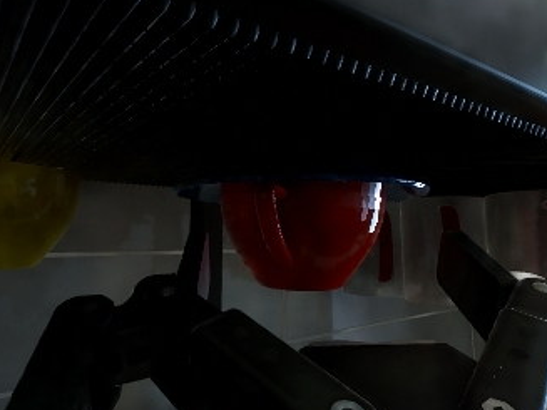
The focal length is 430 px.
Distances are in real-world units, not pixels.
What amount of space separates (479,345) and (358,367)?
77.1 centimetres

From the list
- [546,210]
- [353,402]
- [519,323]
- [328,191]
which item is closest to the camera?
[353,402]

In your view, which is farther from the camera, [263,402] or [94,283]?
[94,283]

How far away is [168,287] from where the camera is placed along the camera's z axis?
11.4 centimetres

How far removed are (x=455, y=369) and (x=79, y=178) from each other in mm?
253

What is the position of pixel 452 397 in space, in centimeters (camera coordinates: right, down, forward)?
(3.4, 3.6, 8.7)

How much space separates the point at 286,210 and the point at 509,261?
27.2 centimetres

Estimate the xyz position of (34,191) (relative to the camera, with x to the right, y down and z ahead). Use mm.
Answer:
(-139, -9, 241)

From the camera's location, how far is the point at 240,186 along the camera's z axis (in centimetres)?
21.7

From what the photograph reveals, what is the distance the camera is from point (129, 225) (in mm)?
398

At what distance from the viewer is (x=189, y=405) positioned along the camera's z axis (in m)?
0.108

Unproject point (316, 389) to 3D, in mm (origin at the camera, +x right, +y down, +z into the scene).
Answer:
(7, 32, 79)

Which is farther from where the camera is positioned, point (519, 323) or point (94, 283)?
point (94, 283)

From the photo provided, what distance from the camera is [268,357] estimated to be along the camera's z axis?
86 mm

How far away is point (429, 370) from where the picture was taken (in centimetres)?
9.3

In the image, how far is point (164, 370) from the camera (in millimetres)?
115

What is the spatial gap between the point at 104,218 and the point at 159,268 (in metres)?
0.072

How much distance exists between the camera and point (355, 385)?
0.089 meters

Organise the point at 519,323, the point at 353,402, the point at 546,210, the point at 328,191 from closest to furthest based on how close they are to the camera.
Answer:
1. the point at 353,402
2. the point at 519,323
3. the point at 328,191
4. the point at 546,210

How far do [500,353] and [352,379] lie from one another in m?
0.030

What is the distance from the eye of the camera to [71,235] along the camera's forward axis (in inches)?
14.39

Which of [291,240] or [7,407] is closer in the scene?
[7,407]
